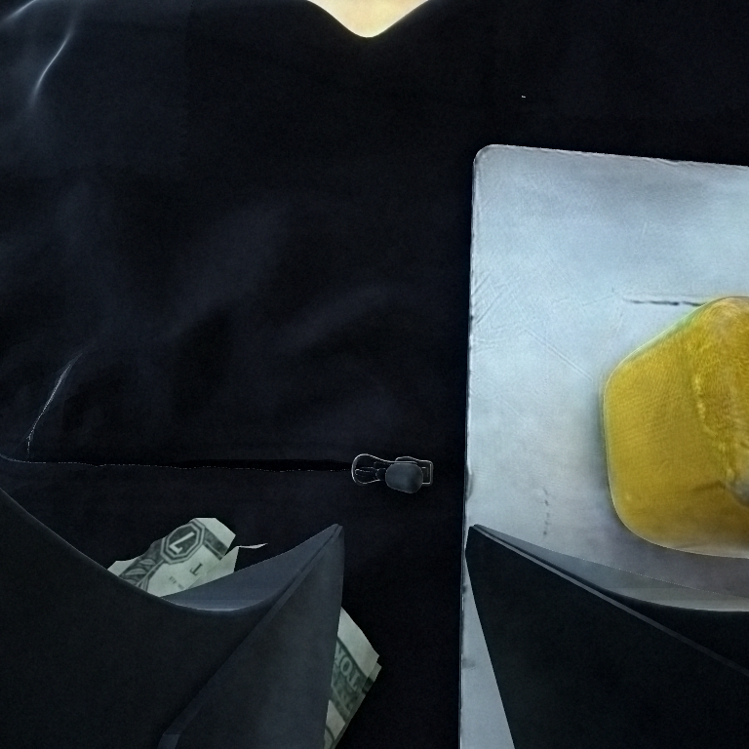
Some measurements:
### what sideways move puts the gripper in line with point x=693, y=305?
right: 115 millimeters

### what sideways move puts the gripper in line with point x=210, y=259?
left: 73 millimeters

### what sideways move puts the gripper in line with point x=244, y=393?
left: 58 millimeters

